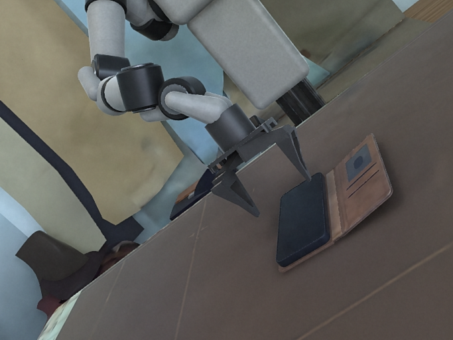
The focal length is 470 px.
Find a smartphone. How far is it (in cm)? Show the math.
Location: (356, 189)
Opposite edges: (277, 241), (384, 165)
Size in pixels = √((384 − 277)² + (241 − 165)²) = 131 px
Physical size ≈ 17.5 cm
Depth = focal length × physical size / size in pixels = 470 × 17.5 / 131 = 62.8 cm
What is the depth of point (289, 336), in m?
0.487
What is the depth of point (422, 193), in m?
0.521
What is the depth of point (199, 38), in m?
1.100
